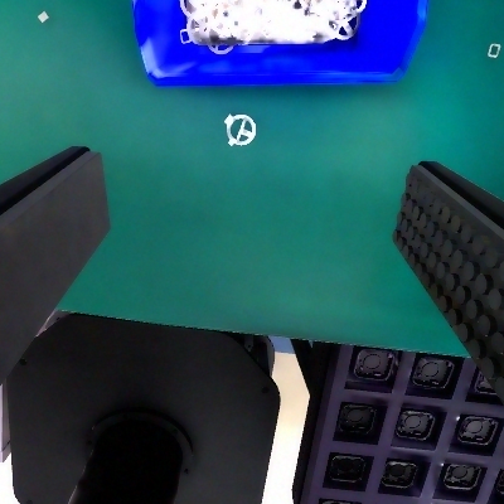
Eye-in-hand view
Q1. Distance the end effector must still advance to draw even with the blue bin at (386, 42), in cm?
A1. 10.8

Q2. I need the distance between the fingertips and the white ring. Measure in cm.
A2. 13.2

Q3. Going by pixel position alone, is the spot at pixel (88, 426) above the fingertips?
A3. no

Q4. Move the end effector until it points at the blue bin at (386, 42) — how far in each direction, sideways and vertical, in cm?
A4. 6.2 to the right / 3.1 up

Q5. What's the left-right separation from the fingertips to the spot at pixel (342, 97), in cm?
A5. 5.1 to the right

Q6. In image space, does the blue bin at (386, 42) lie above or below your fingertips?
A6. above

